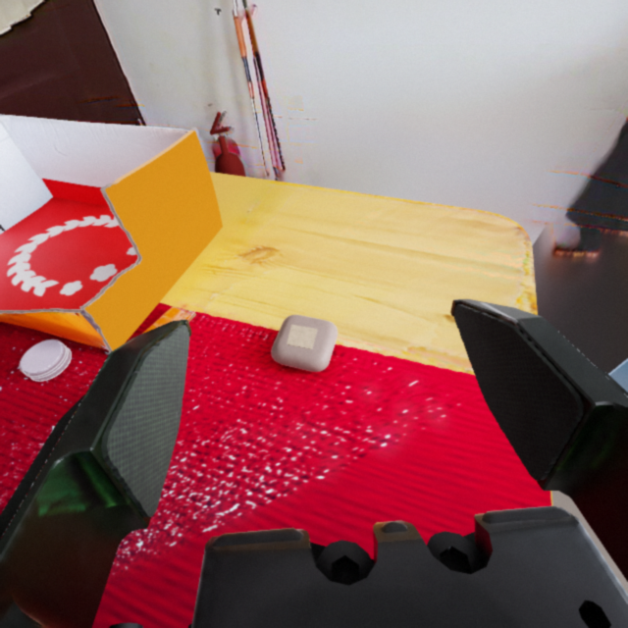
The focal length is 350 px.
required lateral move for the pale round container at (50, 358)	left
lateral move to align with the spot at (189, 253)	left: 5 in
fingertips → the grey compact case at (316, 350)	7 in
